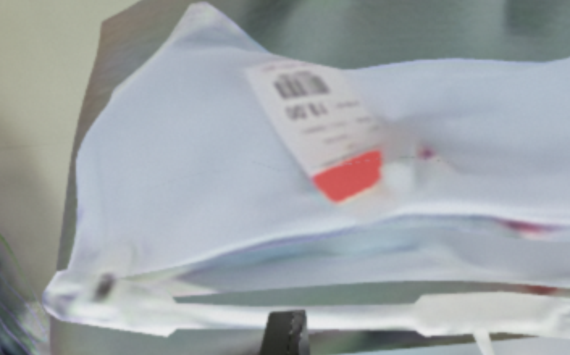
> How far from the lavender garment at column 535, row 168 is the surface at column 207, row 178?
5 inches
> How far does the lavender garment at column 535, row 168 lie from the point of view of this shot?
12 inches
> What is the distance between the camera and the surface at column 207, row 178?
12 inches
> Check which of the surface at column 176, row 63 and the surface at column 244, row 171 is farther from the camera.
the surface at column 176, row 63
> How long would a straight line from the surface at column 561, row 92 to the surface at column 377, row 233 be?
4 inches
